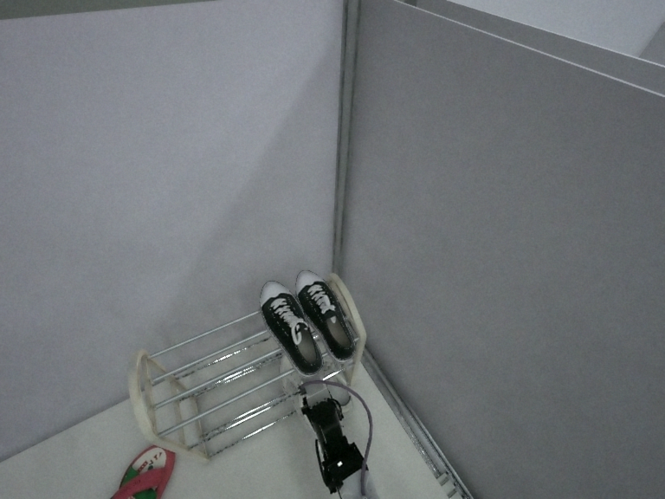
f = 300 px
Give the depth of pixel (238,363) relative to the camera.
1.02 m
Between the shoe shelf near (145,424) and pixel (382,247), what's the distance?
0.60 m
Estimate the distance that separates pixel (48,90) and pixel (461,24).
0.53 m
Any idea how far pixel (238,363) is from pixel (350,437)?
0.42 m
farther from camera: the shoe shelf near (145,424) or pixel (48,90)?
the shoe shelf near (145,424)
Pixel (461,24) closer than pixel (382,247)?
yes
